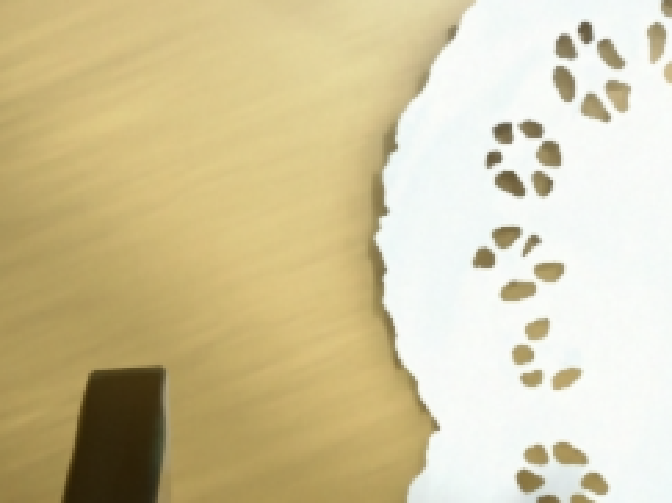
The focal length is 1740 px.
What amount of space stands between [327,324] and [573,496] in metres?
0.05

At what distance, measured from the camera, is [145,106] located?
270mm

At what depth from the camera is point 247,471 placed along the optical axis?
0.896 feet

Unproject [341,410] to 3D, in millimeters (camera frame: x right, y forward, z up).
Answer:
(1, 274, -25)

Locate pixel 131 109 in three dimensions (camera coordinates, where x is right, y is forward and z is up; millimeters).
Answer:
(-32, 269, 22)

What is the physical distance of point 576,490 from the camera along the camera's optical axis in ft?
0.90

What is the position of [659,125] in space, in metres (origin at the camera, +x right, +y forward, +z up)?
(0.050, 0.272, 0.019)

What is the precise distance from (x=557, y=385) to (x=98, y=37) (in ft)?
0.29

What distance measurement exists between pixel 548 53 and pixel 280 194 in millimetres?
46

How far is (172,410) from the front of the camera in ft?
0.89

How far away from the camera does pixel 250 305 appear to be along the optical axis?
0.27 meters

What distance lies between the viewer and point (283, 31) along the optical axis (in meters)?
0.27

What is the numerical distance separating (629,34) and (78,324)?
9.6 cm

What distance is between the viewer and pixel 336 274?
0.27 metres

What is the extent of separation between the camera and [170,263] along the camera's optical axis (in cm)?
27.1

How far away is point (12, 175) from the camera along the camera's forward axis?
0.882 feet
